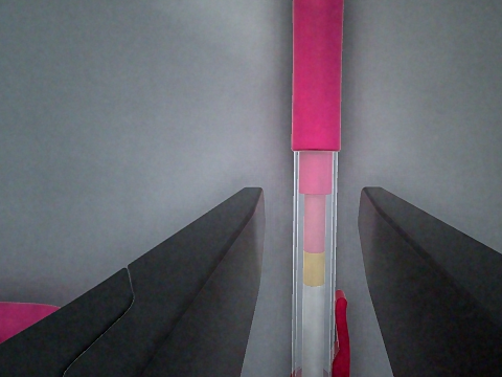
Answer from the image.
<question>How far back from the lens is the pink pen grip @ column 319, row 21, in meters? Roughly is fine.</question>
<answer>0.07 m.</answer>
<question>Gripper pointing at the spot at pixel column 311, row 118 with under 0.04 m of offset from its axis? Reply YES or NO.</question>
<answer>YES.</answer>
<question>need to line up on the spot at pixel column 320, row 28, how much each way
Give it in meters. Roughly is fine.</question>
<answer>Right 0.00 m; up 0.04 m.</answer>
<question>The spot at pixel column 324, row 101: how do the jaws need to move on all three axes to get there, in meters? Roughly is fine.</question>
<answer>Right 0.00 m; up 0.02 m; forward 0.01 m.</answer>
<question>Compute the depth of the spot at pixel column 320, row 28 in camera coordinates. Give it in meters. Roughly is fine.</question>
<answer>0.07 m.</answer>
<question>How far should the fingers shift up or down, in the wrist frame, to be in line with the pink pen grip @ column 319, row 21, in meters? Roughly is fine.</question>
<answer>Up 0.04 m.</answer>
